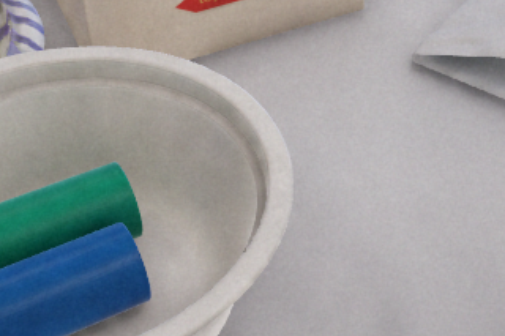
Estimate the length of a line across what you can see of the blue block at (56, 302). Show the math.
Real span ≈ 2.9 cm
Edges: (37, 254), (69, 334)
Apparent span = sqrt((69 - 37)^2 + (334 - 254)^2) = 86 px
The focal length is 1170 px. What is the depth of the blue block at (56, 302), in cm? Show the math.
Distance from the camera = focal length * real span / apparent span = 1170 * 2.9 / 86 = 39.5 cm
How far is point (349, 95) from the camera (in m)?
0.511
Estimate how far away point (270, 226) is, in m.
0.368
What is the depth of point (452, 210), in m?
0.456
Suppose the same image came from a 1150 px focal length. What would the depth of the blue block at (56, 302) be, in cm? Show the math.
Distance from the camera = focal length * real span / apparent span = 1150 * 2.9 / 86 = 38.8 cm
